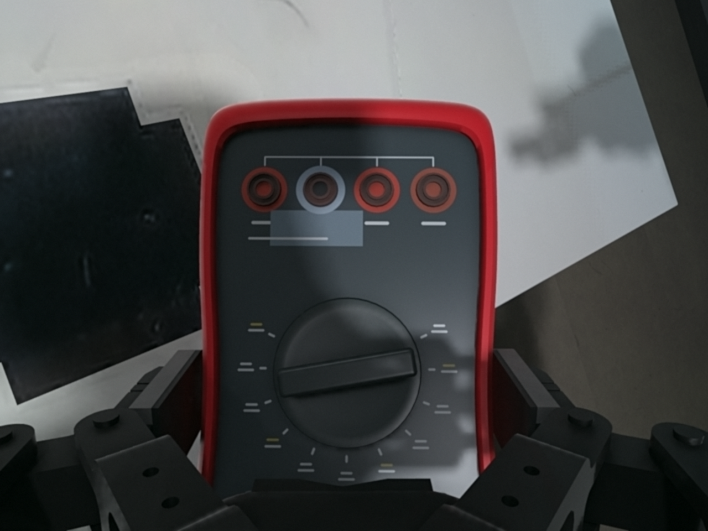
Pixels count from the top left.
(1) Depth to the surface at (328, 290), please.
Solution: Approximately 0.139 meters.
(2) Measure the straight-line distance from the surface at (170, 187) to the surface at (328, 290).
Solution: Approximately 0.209 meters.
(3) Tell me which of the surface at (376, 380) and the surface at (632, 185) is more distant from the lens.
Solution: The surface at (632, 185).
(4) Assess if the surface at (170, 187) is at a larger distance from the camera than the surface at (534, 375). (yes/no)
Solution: Yes.
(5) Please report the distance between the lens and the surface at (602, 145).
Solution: Approximately 0.577 meters.
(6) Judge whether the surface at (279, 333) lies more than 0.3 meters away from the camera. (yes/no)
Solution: No.
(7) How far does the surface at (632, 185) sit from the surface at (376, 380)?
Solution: Approximately 0.583 meters.
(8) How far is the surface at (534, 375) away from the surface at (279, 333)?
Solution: Approximately 0.068 meters.
